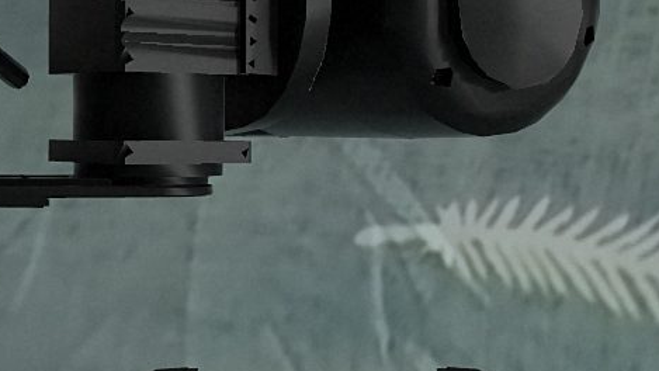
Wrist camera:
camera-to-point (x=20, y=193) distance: 42.3 centimeters.
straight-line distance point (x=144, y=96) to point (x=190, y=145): 1.8 centimeters.
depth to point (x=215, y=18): 43.7 centimeters.
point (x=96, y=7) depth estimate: 42.9 centimeters.
